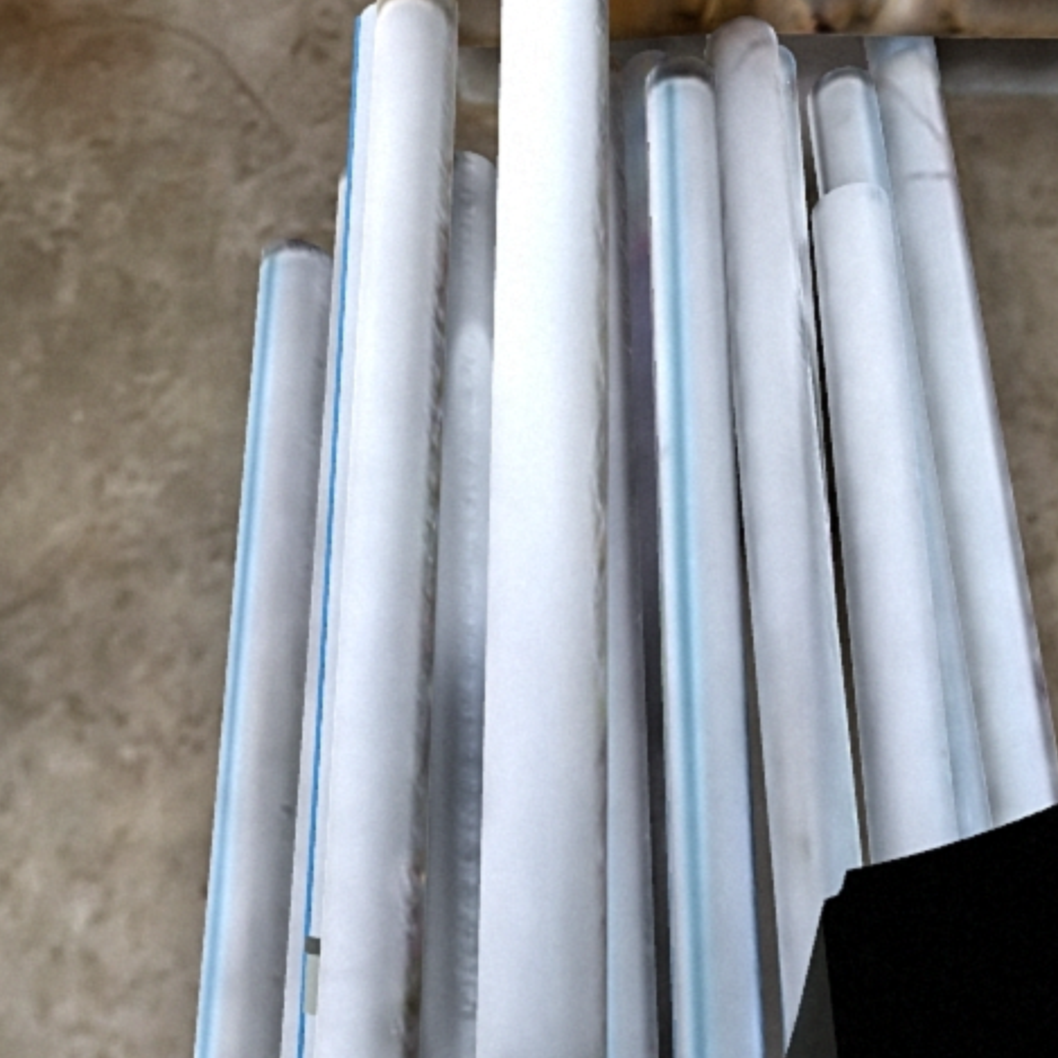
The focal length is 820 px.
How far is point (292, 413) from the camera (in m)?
0.18
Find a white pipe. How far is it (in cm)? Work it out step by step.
Pixel: (567, 700)
Edges: (487, 635), (608, 636)
Size in the image = sqrt((608 - 487)**2 + (636 - 635)**2) = 121 px
True size ~ 1.6 cm
Depth = focal length * true size / size in the image = 820 * 1.6 / 121 = 10.8 cm
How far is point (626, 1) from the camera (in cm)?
18.7
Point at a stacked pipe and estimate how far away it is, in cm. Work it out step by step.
Pixel: (716, 619)
Edges: (661, 605), (741, 602)
Size in the image = sqrt((741 - 661)**2 + (605 - 602)**2) = 80 px
True size ~ 1.6 cm
Depth = focal length * true size / size in the image = 820 * 1.6 / 80 = 16.4 cm
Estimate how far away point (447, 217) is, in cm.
16.2
